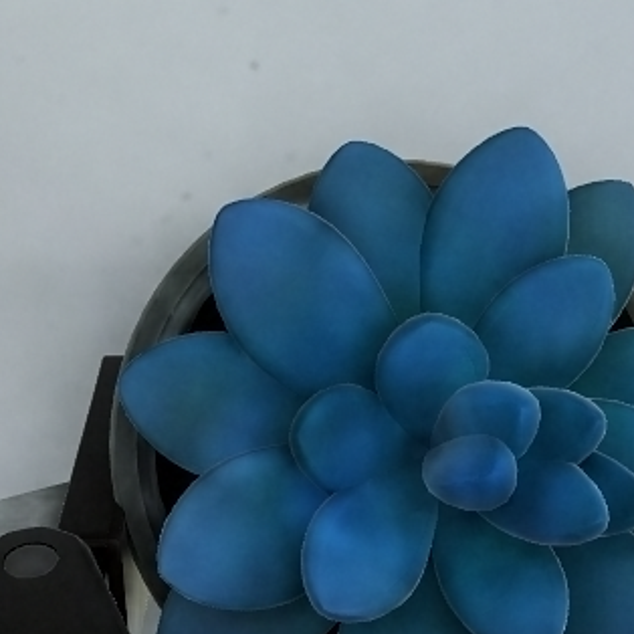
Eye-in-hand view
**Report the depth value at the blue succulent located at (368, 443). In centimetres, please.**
14.0

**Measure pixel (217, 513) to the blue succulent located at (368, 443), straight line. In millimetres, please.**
19

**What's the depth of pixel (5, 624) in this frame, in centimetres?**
12.8

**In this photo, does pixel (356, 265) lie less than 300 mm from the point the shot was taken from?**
Yep

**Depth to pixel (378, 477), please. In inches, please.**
5.6

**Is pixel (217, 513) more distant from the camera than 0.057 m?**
Yep

